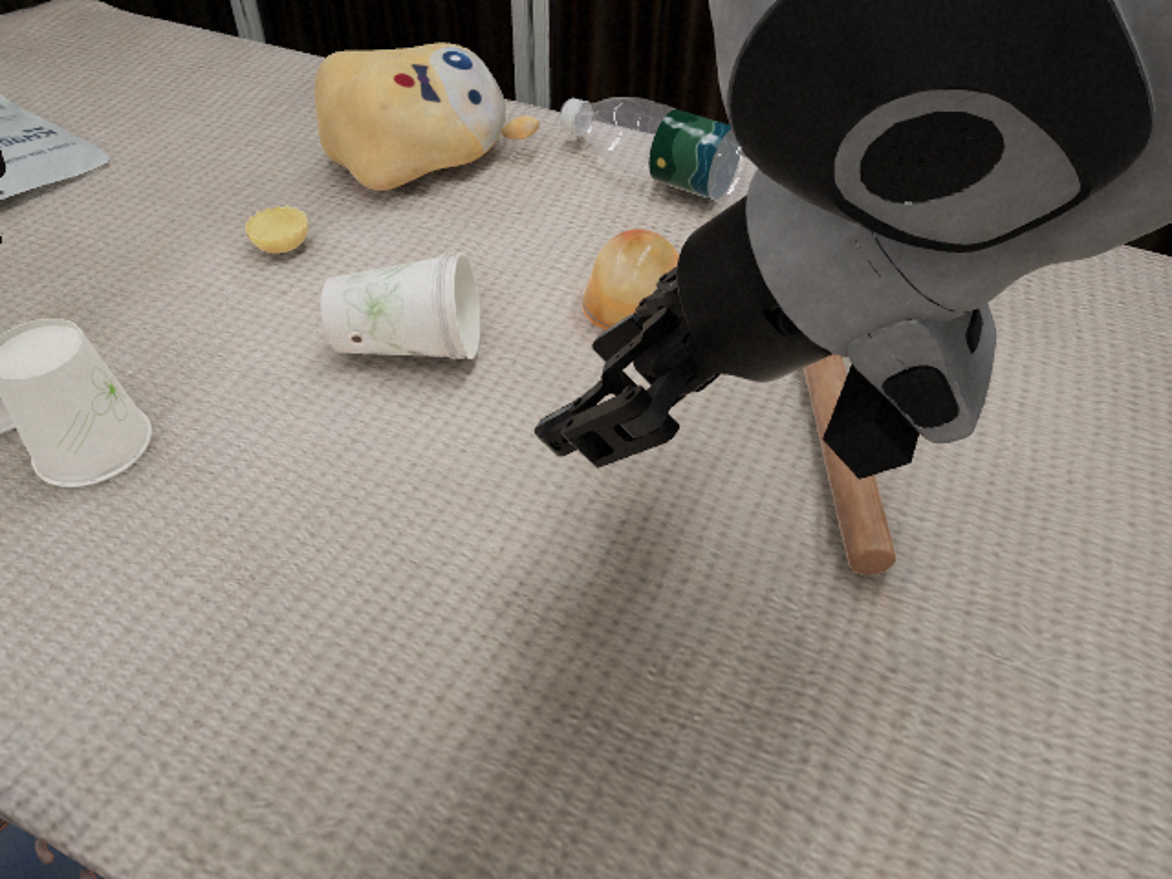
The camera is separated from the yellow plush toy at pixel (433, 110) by 718 millimetres.
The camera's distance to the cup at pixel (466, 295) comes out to 628 millimetres.
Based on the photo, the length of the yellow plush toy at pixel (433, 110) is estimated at 156 millimetres.
